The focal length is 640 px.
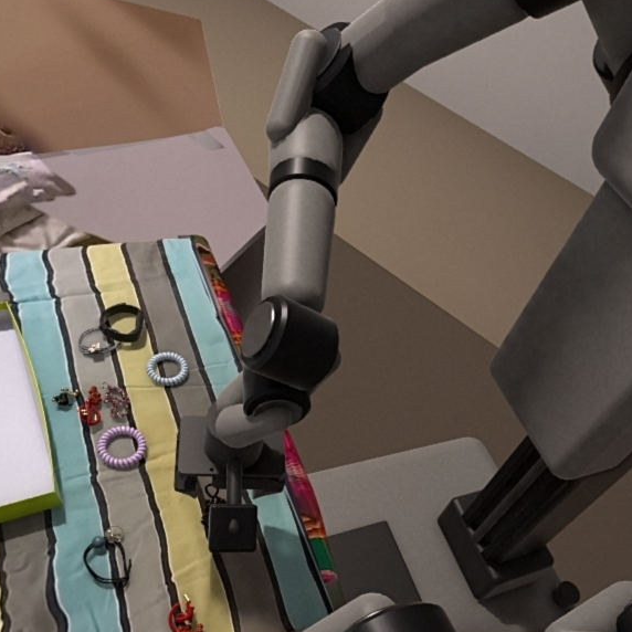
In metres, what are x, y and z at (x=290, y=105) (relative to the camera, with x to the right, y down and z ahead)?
(-0.022, -0.187, 0.596)

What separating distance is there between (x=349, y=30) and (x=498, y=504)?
2.297 ft

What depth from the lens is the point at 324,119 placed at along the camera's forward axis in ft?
2.003

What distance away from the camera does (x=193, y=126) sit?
136.3 centimetres

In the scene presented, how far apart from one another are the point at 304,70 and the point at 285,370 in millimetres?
285

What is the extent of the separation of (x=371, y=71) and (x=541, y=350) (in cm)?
31.7

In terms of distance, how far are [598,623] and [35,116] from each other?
3.997 feet

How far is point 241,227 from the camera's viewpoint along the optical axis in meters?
1.304

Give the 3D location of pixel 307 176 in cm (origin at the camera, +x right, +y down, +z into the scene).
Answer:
(-0.6, -12.0, 57.2)

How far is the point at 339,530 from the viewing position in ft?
3.505

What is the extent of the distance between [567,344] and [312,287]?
0.270 meters

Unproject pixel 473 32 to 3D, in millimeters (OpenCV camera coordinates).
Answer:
(132, -234, 551)

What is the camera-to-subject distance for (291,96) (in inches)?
23.51

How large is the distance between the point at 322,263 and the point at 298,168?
0.094 metres

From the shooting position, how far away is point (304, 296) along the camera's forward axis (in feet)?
1.691

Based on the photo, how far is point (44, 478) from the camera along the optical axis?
0.709 meters

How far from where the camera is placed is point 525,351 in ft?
2.204

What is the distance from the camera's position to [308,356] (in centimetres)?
49.0
